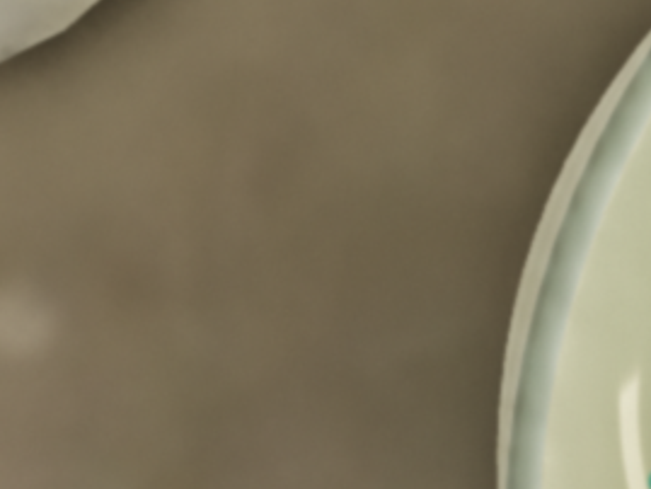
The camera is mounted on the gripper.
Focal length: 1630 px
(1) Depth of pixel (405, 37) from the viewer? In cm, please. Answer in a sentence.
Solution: The camera sees pixel (405, 37) at a depth of 21.5 cm.
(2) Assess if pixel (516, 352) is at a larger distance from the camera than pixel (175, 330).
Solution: no
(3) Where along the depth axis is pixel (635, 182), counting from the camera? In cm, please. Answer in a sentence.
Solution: The distance from the camera to pixel (635, 182) is 19.9 cm.
